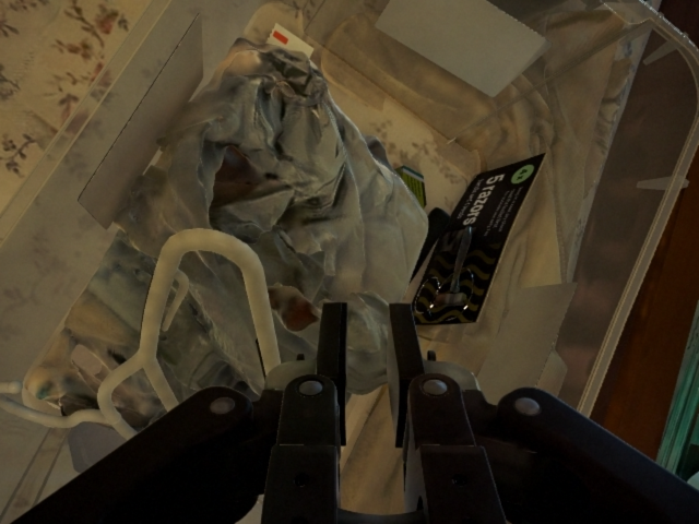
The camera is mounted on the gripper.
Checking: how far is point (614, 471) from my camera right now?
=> roughly 101 mm
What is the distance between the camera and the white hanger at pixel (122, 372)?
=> roughly 341 mm
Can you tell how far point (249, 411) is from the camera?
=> roughly 118 mm
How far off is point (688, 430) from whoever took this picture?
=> roughly 698 mm
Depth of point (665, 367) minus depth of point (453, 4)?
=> roughly 124 mm
